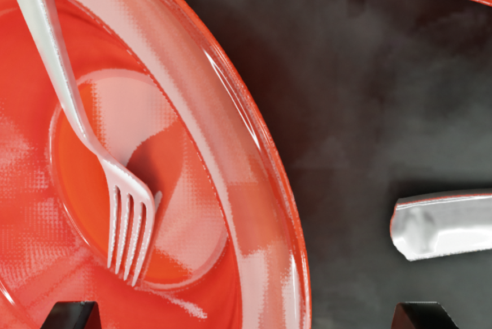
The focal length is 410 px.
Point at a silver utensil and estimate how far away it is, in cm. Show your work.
Pixel: (454, 227)
Opposite edges: (445, 191), (454, 254)
Span in pixels = √((454 - 445)² + (254 - 191)²) = 64 px
Physical span ≈ 1.7 cm
Depth = focal length × physical span / span in pixels = 410 × 1.7 / 64 = 10.9 cm
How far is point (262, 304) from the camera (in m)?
0.086
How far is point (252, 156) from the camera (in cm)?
7.7
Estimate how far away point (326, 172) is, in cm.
12.4
